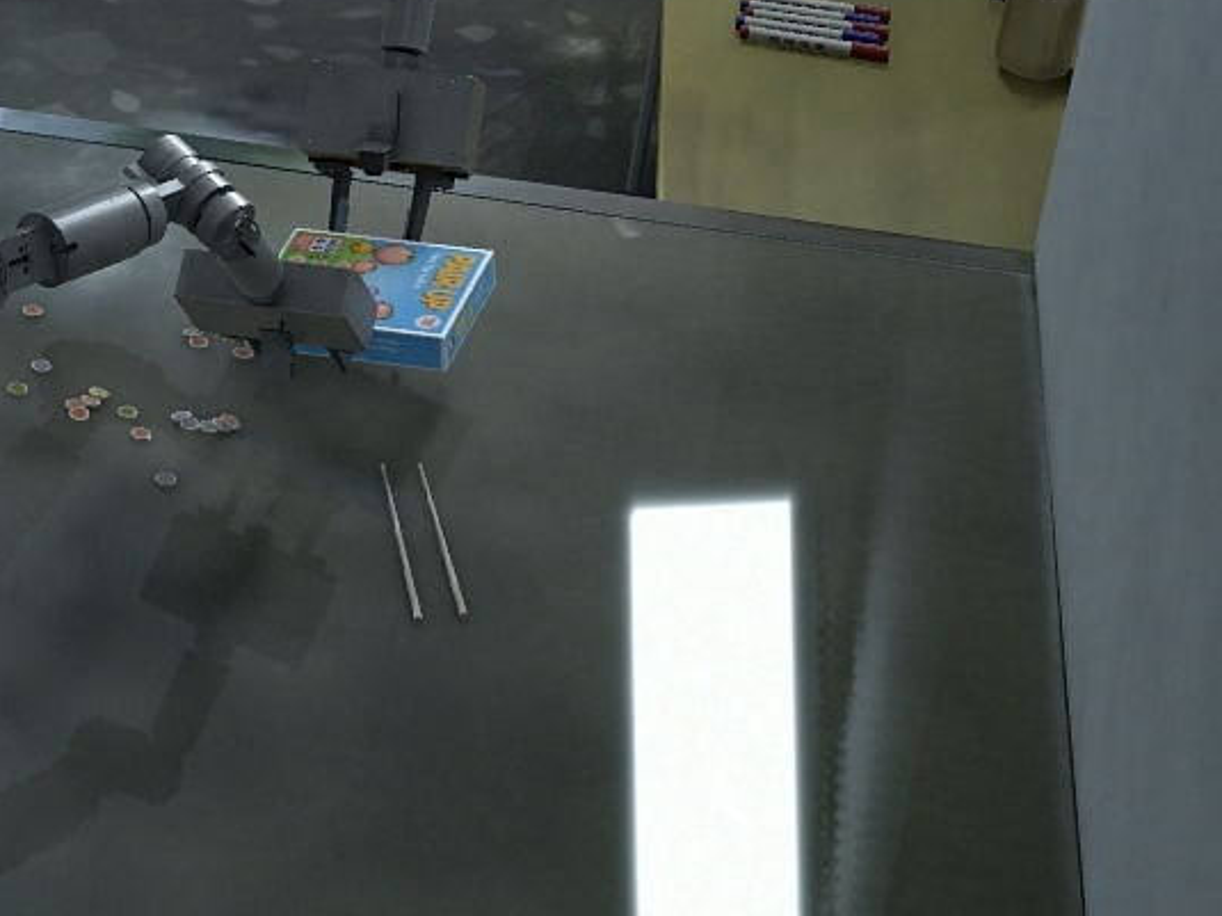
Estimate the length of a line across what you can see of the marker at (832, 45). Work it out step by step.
Actual size ≈ 15.0 cm
Edge pixels: (740, 31), (888, 55)
Size in the image = √((888 − 740)² + (55 − 31)²) = 150 px
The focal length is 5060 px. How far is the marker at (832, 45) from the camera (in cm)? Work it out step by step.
Depth = focal length × actual size / size in the image = 5060 × 15.0 / 150 = 506.0 cm
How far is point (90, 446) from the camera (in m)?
4.304
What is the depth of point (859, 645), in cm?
419.4
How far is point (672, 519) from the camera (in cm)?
431.5
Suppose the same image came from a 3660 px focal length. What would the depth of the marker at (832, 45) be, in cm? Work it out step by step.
Depth = focal length × actual size / size in the image = 3660 × 15.0 / 150 = 366.0 cm
